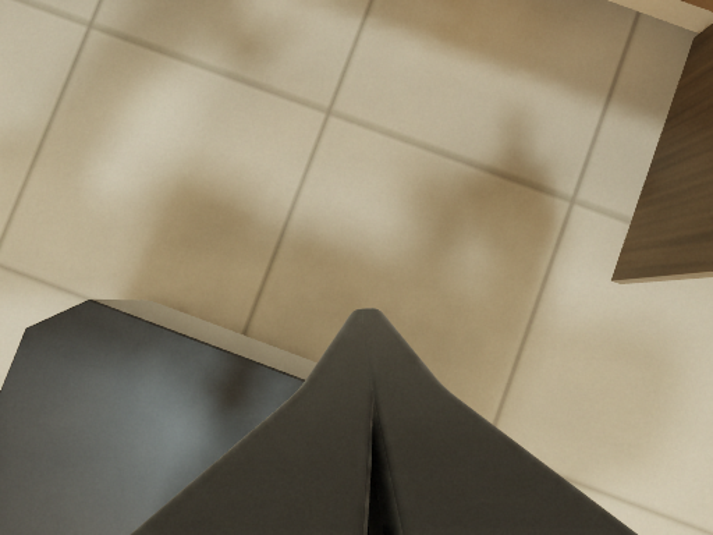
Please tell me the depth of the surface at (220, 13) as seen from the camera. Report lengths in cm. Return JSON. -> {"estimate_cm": 99.5}
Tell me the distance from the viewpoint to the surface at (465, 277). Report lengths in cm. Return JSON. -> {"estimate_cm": 96.4}
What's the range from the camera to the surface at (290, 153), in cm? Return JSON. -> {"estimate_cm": 97.9}
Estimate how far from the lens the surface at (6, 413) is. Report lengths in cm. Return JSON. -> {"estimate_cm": 69.9}
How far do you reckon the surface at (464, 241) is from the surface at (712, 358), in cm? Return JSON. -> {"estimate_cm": 46.3}
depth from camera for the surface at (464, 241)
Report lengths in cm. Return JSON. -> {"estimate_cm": 96.8}
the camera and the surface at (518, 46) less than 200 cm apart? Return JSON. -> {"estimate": true}
